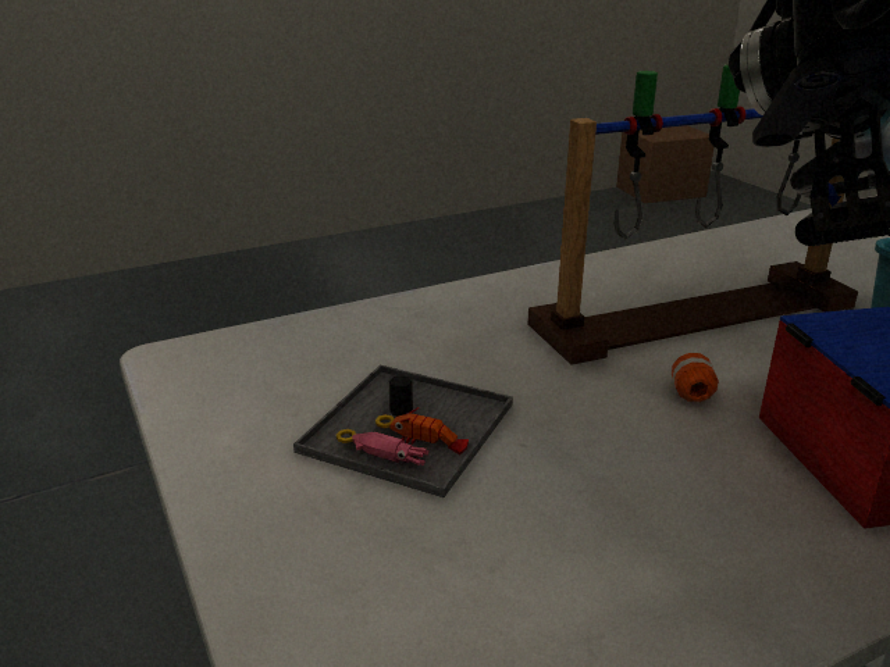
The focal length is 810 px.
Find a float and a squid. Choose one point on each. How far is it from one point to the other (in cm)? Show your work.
Float: at (686, 370), depth ~ 63.8 cm
Squid: at (405, 450), depth ~ 56.4 cm
Gap across the image ~ 22.3 cm
Depth gap = 63.8 - 56.4 = 7.4 cm
Distance = sqrt(gap across the image**2 + depth gap**2) = sqrt(22.3**2 + 7.4**2) = 23.5 cm
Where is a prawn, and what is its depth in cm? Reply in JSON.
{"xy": [409, 428], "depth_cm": 59.1}
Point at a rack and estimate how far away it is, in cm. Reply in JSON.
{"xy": [725, 309], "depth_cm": 79.4}
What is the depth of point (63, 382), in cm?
208.9
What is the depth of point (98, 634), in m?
1.36
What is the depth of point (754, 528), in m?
0.52
